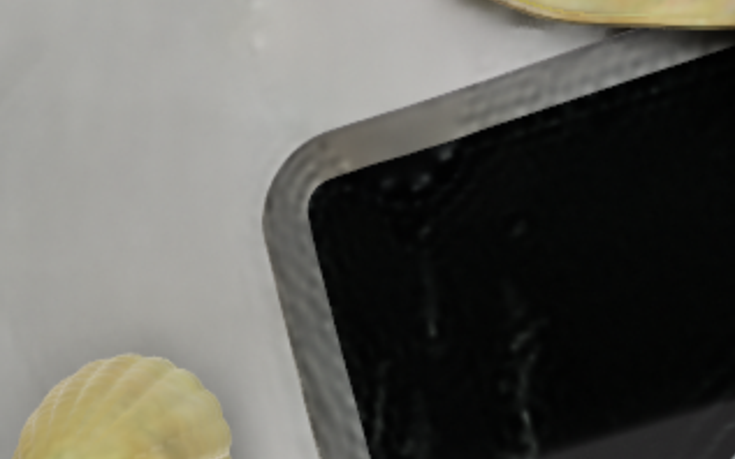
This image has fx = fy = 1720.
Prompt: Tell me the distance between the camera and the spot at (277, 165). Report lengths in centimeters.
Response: About 26 cm

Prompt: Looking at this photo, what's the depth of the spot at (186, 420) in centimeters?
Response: About 24 cm

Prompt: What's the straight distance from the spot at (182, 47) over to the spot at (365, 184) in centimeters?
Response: About 4 cm

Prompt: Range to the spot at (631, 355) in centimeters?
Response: About 24 cm

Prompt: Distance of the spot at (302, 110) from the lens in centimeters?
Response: About 26 cm

